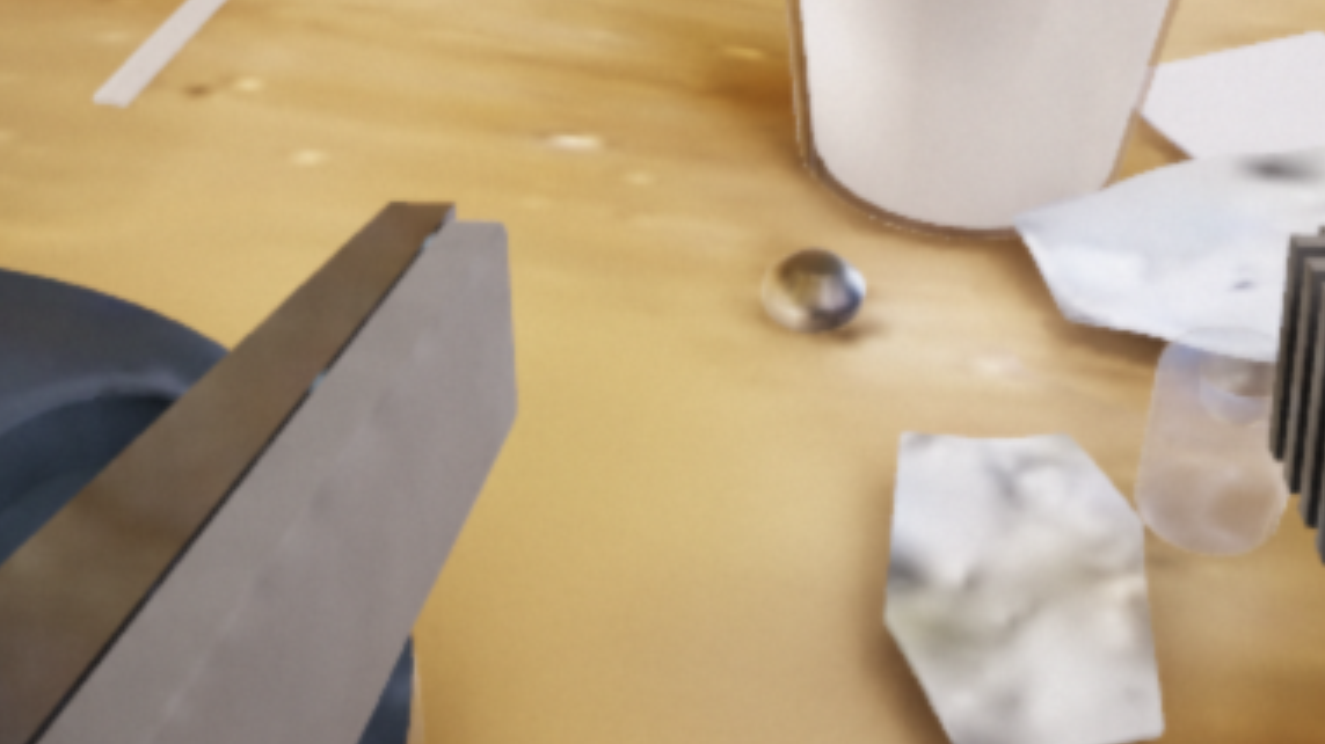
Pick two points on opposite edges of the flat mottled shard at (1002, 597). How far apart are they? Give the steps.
Actual size ≈ 3.6 cm
Edges: (883, 610), (1147, 583)
Apparent size = √((1147 − 883)² + (610 − 583)²) = 265 px
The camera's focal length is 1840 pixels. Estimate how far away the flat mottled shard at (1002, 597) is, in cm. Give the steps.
Distance from the camera = focal length × actual size / apparent size = 1840 × 3.6 / 265 = 25.0 cm
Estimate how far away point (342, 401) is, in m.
0.074
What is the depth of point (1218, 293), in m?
0.305
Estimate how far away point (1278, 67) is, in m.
0.373
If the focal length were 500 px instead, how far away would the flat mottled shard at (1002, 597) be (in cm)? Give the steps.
Distance from the camera = focal length × actual size / apparent size = 500 × 3.6 / 265 = 6.8 cm
